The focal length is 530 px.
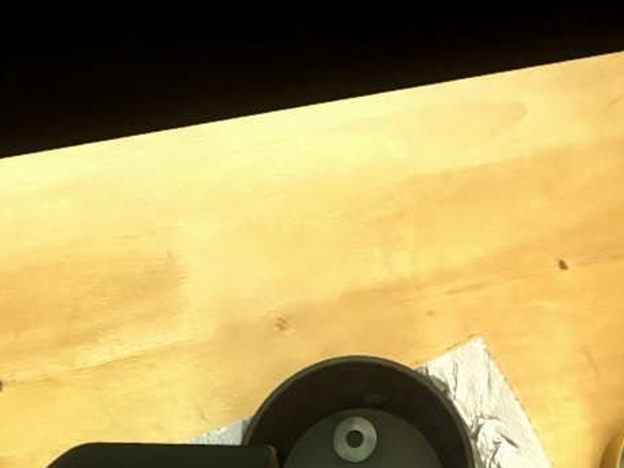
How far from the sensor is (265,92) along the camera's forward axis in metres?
0.621

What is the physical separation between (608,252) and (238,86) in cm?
45.9

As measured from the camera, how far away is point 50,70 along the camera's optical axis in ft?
2.015

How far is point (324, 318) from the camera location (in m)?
0.273

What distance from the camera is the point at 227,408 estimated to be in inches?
9.98

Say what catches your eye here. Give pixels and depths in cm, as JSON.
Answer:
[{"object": "washer", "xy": [339, 437], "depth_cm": 23.3}]

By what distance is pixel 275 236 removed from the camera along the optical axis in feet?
0.995

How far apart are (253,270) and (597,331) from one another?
0.182m

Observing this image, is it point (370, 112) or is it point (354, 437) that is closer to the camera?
point (354, 437)

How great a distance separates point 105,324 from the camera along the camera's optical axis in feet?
0.933

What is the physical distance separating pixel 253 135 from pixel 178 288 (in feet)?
0.366

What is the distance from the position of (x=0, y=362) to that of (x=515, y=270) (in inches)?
10.49

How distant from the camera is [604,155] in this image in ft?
1.019

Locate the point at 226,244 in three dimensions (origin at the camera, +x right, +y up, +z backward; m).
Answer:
(-0.046, -0.006, -0.304)

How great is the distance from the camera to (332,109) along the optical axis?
352 mm

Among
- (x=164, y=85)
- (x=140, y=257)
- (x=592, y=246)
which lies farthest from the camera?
(x=164, y=85)

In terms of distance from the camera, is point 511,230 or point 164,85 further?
point 164,85

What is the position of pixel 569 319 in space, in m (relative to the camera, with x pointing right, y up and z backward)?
(0.132, -0.044, -0.257)
